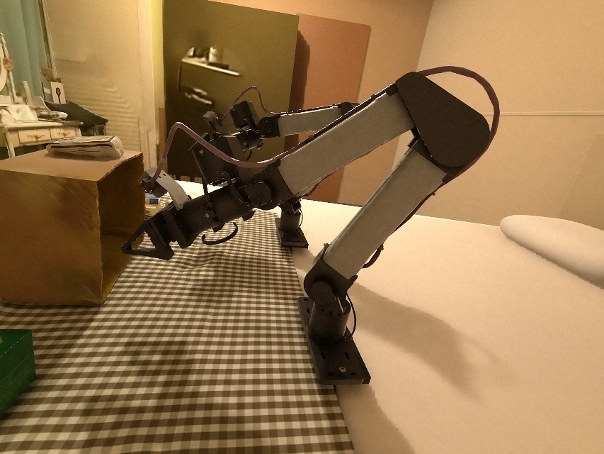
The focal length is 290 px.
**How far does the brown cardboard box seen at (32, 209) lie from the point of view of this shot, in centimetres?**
Its depth is about 44.2 cm.

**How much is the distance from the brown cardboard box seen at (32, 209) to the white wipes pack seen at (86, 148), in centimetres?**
Roughly 16.3 cm in a straight line.

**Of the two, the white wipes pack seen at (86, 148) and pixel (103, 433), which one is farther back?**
The white wipes pack seen at (86, 148) is more distant.

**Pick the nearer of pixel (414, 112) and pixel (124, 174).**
The nearer one is pixel (414, 112).

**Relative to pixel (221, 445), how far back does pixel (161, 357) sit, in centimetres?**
About 10.2 cm further away.

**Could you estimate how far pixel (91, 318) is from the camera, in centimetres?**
That's 48.5 cm.

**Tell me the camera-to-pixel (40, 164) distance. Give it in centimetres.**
Roughly 47.0 cm.

